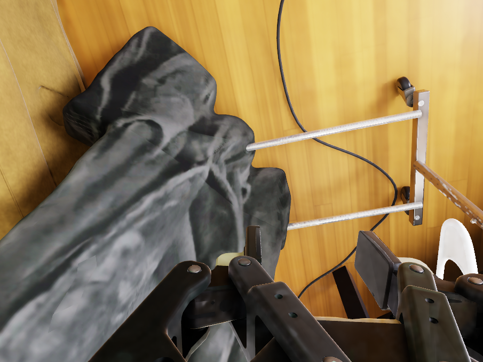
How far past the fingertips, in the pointing direction, is the white coat hanger @ column 459, row 250? I need it in meters.

0.106 metres

How far should I advance the hand so its fingertips are level with the spot at column 99, row 330? I need it in meters.

0.136 metres

In the image from the wrist camera, what shift lines the gripper up on the spot at column 99, row 330? I need it in meters.

0.190 metres to the left, then 0.164 metres down

wrist cam: the white coat hanger @ column 459, row 250 above or below the jaws' center line, how far
I need it in meters.

0.055 metres down

From the tips of the fingers, how far forward along the approach axis is the spot at column 142, row 271? I need it in meters.

0.230 metres

How far must the end effector travel sideways and vertically to aim directly at the spot at column 142, row 271? I need it in meters.

0.172 metres to the left, then 0.148 metres down

How far does the hand need to go straight ahead to be even with the spot at column 160, row 238? I need it in meters.

0.299 metres

Left or right: where is the white coat hanger @ column 459, row 250 relative to the jaws?

right

